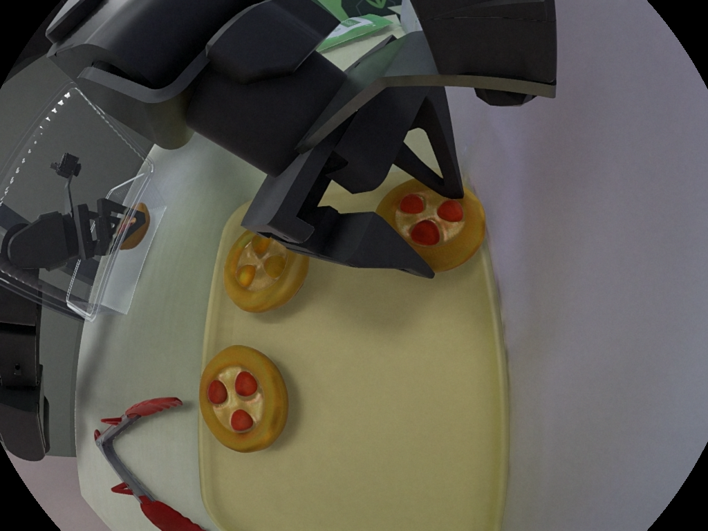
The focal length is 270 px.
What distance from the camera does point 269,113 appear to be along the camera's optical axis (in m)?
0.078

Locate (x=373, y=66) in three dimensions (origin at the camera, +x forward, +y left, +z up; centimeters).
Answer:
(6.3, -0.6, 5.7)

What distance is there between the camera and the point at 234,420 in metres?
0.138

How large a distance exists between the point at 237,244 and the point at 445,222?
0.152 meters

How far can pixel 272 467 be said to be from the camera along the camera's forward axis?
5.80 inches

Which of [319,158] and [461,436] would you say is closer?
[319,158]

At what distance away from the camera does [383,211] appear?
0.565 ft

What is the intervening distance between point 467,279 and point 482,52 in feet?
0.485

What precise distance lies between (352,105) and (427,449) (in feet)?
0.557

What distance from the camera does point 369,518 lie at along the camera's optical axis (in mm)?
118

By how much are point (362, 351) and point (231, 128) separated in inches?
5.61

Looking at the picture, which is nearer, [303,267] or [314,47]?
[314,47]

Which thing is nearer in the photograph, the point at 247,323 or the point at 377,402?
the point at 377,402

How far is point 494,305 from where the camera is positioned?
0.473 ft

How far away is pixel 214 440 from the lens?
164 millimetres

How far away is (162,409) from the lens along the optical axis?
19.0 cm

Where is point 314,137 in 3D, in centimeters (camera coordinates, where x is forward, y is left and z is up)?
(7.5, 1.2, 3.8)
